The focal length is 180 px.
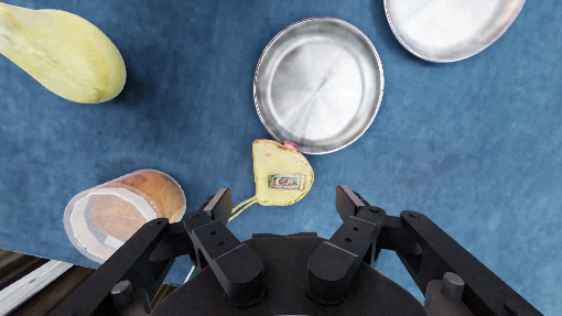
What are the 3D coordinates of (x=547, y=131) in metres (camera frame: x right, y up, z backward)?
(0.316, 0.031, -0.215)

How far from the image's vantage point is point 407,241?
0.093 metres

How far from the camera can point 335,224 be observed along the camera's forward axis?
244 mm

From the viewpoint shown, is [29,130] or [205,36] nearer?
[205,36]

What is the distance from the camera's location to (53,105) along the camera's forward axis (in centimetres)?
20.9

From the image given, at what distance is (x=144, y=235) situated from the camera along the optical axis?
0.284 feet

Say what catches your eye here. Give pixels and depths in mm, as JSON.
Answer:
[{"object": "metal plate", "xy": [332, 60], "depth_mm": 195}, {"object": "yellow wedge", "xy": [279, 163], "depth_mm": 191}, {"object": "clear round jar", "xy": [163, 187], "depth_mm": 204}, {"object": "yellow pear", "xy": [90, 54], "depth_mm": 154}]

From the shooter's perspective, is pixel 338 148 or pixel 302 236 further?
pixel 338 148

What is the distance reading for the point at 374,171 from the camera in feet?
0.744

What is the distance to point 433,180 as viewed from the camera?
0.753 feet

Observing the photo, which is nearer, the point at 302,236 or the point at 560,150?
the point at 302,236

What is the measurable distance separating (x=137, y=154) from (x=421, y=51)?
345 mm

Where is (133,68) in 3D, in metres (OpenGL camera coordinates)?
(-0.163, 0.099, -0.200)

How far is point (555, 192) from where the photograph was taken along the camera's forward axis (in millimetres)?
233

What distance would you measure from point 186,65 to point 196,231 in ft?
0.630

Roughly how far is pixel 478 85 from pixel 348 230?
10.12 inches

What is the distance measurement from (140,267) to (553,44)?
1.329 feet

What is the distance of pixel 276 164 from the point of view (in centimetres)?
19.1
